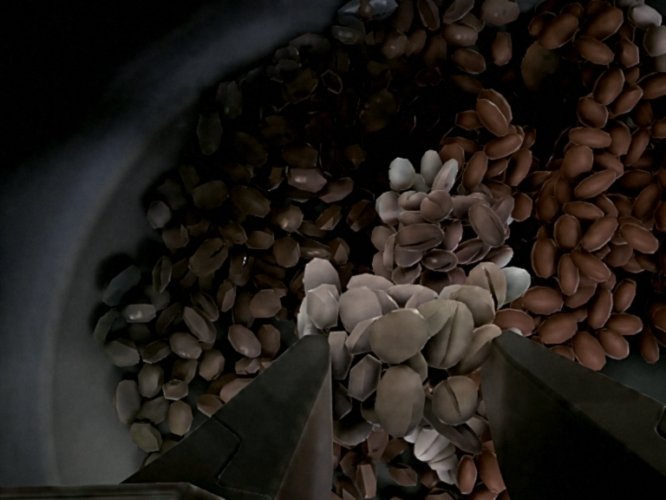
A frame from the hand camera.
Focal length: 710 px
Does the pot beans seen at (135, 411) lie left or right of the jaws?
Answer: Left
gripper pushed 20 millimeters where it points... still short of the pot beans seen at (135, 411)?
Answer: Yes
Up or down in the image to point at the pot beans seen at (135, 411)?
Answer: Down
